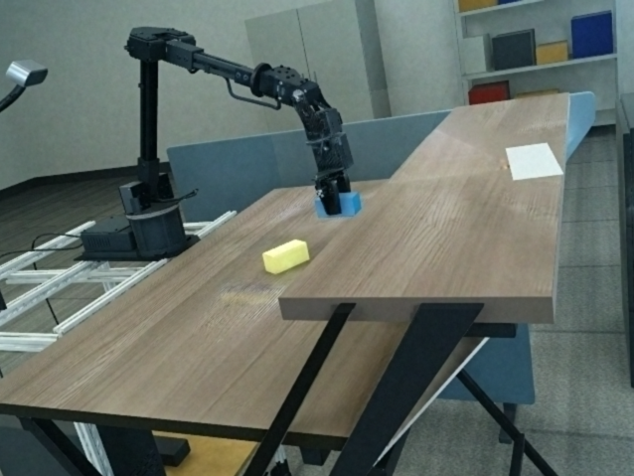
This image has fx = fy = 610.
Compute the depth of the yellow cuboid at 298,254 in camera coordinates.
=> The camera is separated from the yellow cuboid at 298,254 by 89.4 cm.
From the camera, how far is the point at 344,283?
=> In this image, the depth of the point at 344,283 is roughly 47.8 cm.
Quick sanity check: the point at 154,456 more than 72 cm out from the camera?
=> Yes
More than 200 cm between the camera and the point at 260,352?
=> No
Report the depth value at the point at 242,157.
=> In camera coordinates, the point at 242,157 has a depth of 161.1 cm.
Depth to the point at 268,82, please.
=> Measured from the camera, the point at 268,82 is 86.2 cm away.
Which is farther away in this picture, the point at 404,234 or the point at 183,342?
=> Comparing the point at 183,342 and the point at 404,234, the more distant object is the point at 183,342.
